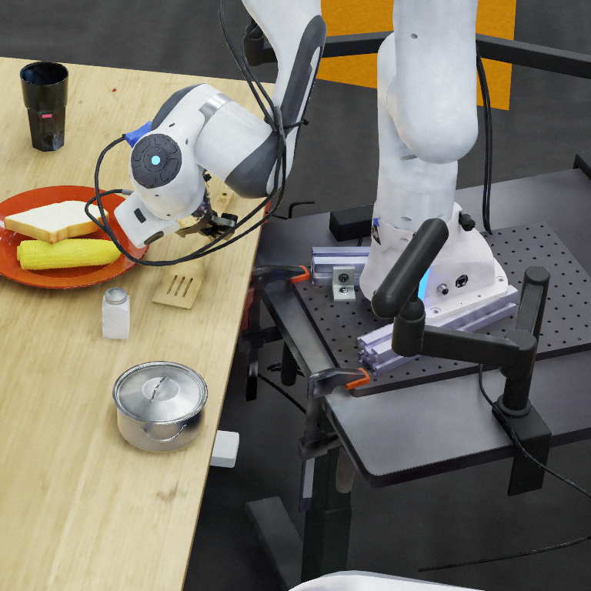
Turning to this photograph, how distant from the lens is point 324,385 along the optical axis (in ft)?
7.447

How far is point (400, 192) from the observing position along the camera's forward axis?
7.394ft

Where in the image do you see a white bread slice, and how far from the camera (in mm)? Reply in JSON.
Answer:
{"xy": [68, 219], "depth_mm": 2366}

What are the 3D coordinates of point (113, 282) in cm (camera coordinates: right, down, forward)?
(-26.5, -2.0, 233.5)

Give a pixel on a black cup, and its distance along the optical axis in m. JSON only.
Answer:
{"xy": [44, 109], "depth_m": 2.535}

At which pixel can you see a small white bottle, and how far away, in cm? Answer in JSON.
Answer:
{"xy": [121, 308], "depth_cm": 220.0}

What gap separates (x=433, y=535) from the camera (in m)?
3.093

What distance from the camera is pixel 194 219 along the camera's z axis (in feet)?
7.161

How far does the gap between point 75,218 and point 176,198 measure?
0.337 metres

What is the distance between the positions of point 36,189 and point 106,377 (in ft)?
1.407

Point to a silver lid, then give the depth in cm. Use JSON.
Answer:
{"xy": [147, 388], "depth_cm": 207.0}

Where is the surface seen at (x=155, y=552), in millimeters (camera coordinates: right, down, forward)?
(-168, 308, 1927)

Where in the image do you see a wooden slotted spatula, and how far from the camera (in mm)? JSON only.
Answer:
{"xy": [183, 270], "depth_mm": 2353}

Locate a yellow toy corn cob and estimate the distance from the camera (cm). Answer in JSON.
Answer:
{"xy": [51, 254], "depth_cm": 231.8}

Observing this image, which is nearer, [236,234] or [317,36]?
[317,36]

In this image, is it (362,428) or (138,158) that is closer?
(138,158)

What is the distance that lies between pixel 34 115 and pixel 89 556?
35.03 inches

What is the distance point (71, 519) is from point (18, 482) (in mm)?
94

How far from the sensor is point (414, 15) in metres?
2.084

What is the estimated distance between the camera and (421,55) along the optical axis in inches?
82.80

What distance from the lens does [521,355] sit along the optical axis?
75.77 inches

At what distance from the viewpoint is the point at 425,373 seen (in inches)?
91.62

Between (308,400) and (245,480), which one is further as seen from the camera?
(245,480)
